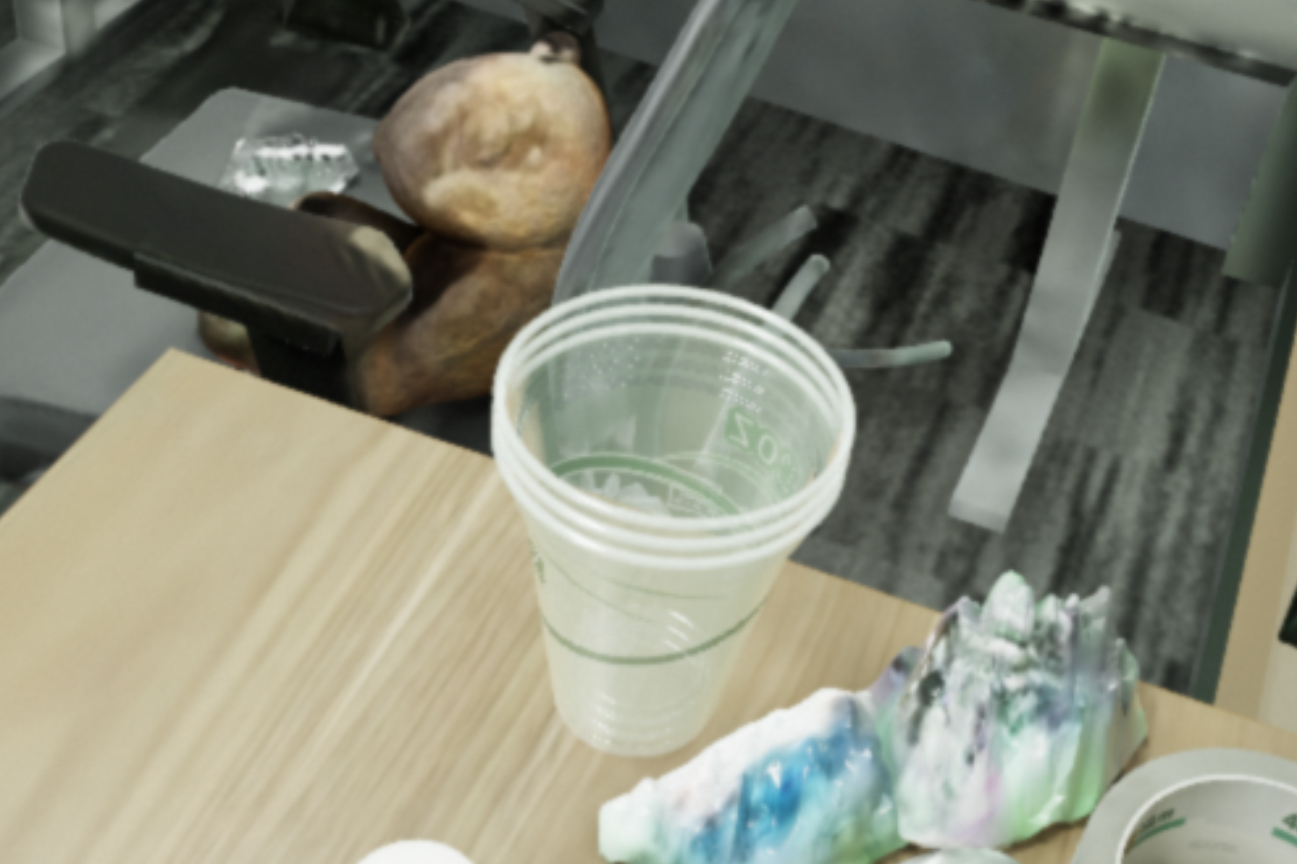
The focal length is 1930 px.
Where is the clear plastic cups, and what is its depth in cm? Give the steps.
Location: (749, 439)
Endpoints: (494, 410), (855, 410)
Apparent size = 855 - 494 = 361 px
Real size ≈ 9.5 cm
Distance = focal length * real size / apparent size = 1930 * 9.5 / 361 = 50.8 cm
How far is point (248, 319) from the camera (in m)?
1.21
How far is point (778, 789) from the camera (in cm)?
55.0
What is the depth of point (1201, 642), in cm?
212.0
